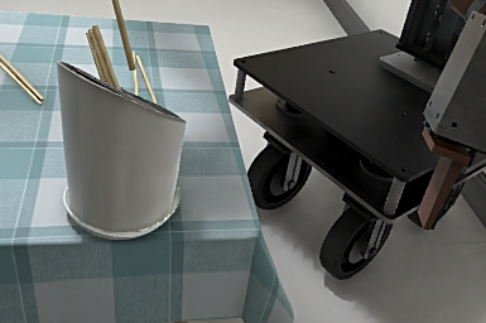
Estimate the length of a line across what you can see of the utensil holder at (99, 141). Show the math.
Real span ≈ 11.0 cm
Edge pixels: (63, 142), (179, 161)
Apparent span = √((179 − 63)² + (161 − 142)²) = 118 px
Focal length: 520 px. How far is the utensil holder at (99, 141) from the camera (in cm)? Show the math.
Distance = focal length × real span ÷ apparent span = 520 × 11.0 ÷ 118 = 48.5 cm
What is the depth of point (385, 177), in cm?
97.0
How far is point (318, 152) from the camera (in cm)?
102.4
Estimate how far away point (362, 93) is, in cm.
107.1
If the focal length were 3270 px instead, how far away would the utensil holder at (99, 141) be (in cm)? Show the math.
Distance = focal length × real span ÷ apparent span = 3270 × 11.0 ÷ 118 = 304.8 cm
